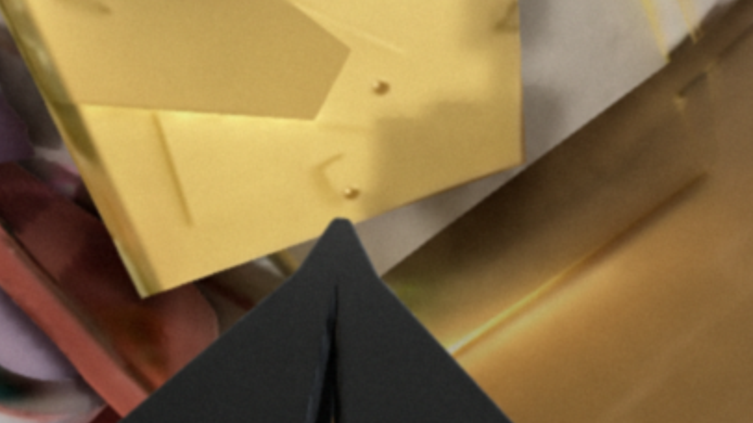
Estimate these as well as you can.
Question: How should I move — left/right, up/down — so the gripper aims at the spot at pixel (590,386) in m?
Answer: right 0.114, down 0.123

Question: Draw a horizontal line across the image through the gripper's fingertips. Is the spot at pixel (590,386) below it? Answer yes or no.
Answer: yes

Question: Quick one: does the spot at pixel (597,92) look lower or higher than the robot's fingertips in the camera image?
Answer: higher

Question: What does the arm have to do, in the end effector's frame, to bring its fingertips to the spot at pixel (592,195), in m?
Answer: right 0.214, down 0.160, forward 0.243

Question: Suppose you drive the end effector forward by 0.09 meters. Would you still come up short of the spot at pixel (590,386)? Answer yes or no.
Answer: no

